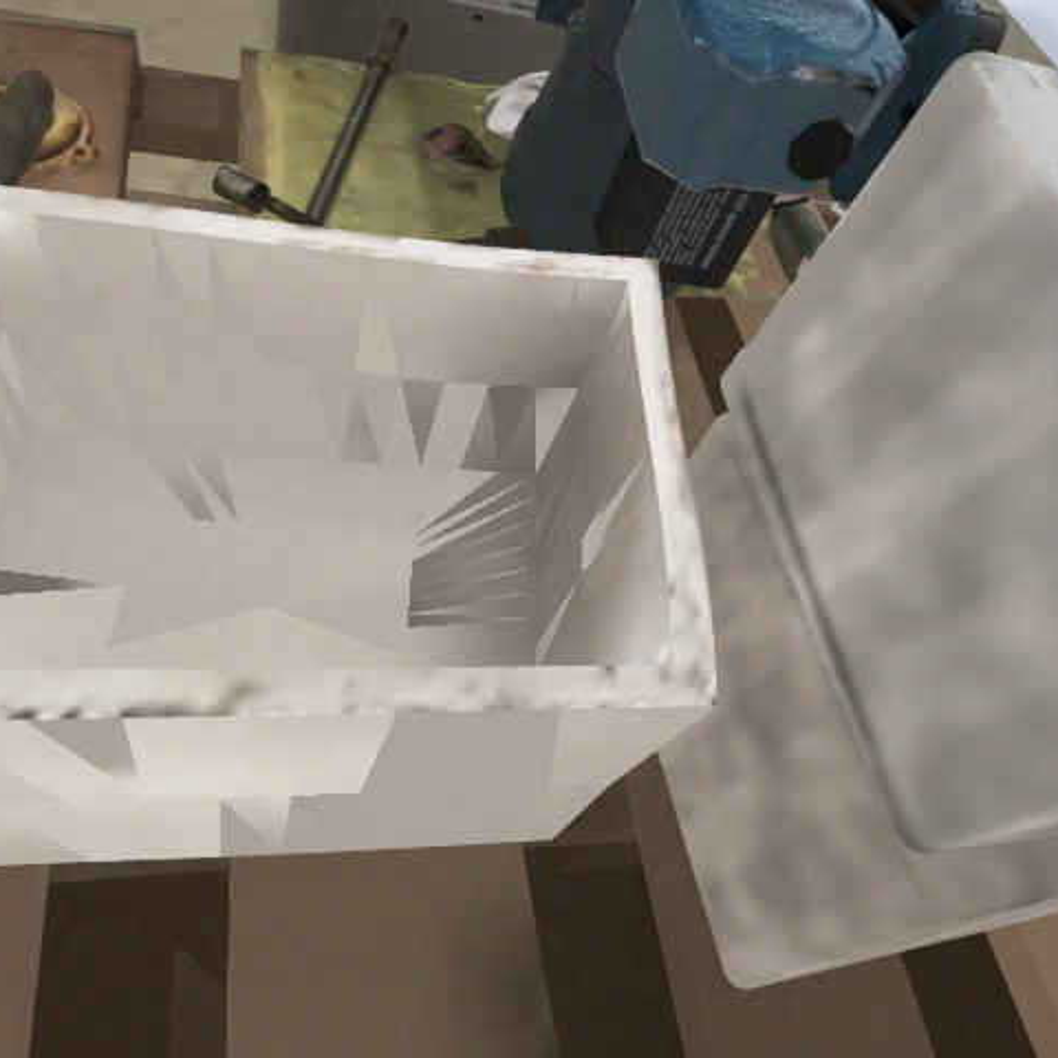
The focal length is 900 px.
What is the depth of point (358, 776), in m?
0.252
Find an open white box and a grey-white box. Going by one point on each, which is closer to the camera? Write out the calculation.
Open white box: pixel (51, 567), depth ≈ 33.2 cm
Grey-white box: pixel (933, 389), depth ≈ 22.1 cm
Depths: 22.1 < 33.2
Closer to the camera: grey-white box
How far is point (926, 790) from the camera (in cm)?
22.2
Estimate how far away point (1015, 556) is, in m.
0.198
